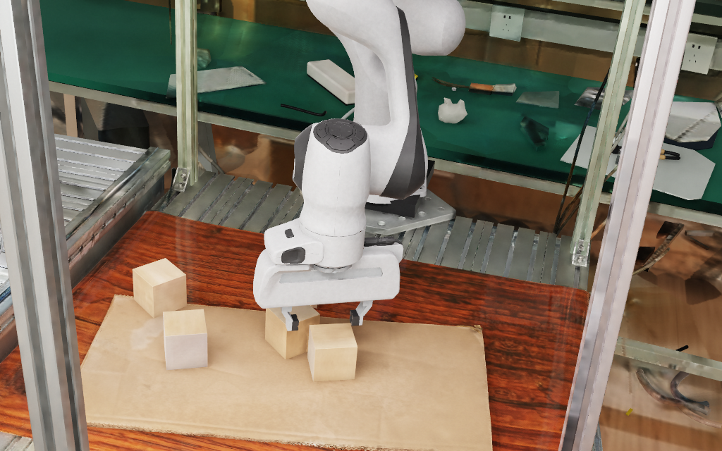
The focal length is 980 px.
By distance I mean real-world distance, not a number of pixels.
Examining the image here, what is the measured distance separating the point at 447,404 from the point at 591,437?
397 mm

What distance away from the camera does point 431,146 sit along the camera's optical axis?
7.126ft

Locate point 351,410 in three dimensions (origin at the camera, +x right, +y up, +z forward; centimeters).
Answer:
(-1.3, -25.4, 134.3)

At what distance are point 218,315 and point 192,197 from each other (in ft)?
1.338

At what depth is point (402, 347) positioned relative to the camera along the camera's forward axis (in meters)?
1.474

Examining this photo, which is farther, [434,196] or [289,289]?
[434,196]

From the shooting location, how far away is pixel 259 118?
2.268 metres

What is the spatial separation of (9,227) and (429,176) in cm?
133.0

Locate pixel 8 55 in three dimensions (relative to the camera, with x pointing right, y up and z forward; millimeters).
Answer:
(-208, 100, 577)

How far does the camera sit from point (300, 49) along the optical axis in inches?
104.92

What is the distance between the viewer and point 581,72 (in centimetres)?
262.2

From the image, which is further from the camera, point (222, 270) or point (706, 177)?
point (706, 177)

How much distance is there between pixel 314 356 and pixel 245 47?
4.783 ft

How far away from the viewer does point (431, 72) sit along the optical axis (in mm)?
2581

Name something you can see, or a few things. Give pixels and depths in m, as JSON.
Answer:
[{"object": "flat white box", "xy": [328, 70], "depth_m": 2.436}, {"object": "wooden block", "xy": [331, 359], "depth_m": 1.376}]

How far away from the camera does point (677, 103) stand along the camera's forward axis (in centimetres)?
250.2

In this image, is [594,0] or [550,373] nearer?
[550,373]

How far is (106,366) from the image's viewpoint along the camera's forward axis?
1.387 m
